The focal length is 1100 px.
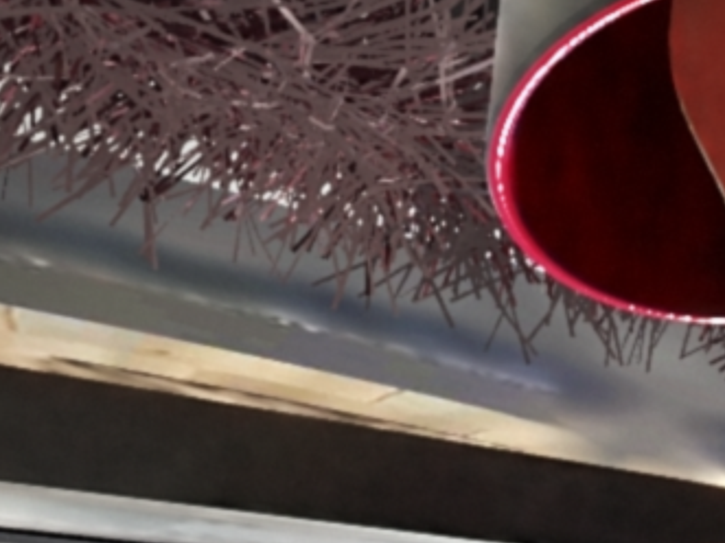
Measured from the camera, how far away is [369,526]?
1.450 ft

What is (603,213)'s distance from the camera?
0.651 feet

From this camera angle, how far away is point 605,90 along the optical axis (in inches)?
8.36

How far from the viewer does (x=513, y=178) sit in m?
0.174

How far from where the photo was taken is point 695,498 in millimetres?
490

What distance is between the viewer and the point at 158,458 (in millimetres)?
435

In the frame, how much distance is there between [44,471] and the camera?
0.423 m
